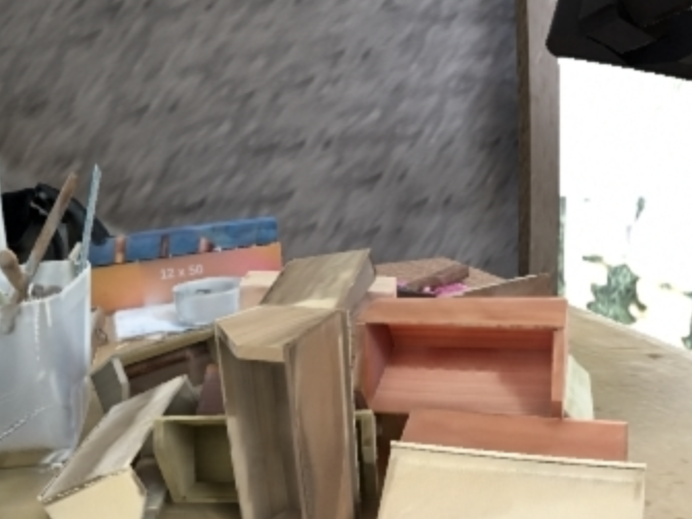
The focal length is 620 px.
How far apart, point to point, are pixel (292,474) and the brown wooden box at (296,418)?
Approximately 3.6 inches.

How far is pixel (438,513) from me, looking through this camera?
Approximately 10.3 inches.

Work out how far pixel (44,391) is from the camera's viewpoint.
Approximately 15.0 inches.

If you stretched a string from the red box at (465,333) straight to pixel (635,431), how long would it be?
Approximately 5.8 inches.

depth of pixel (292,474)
Approximately 12.6 inches.

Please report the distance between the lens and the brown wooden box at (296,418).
Approximately 9.6 inches.

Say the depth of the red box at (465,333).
Approximately 15.2 inches.

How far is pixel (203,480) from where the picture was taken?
Approximately 14.3 inches.

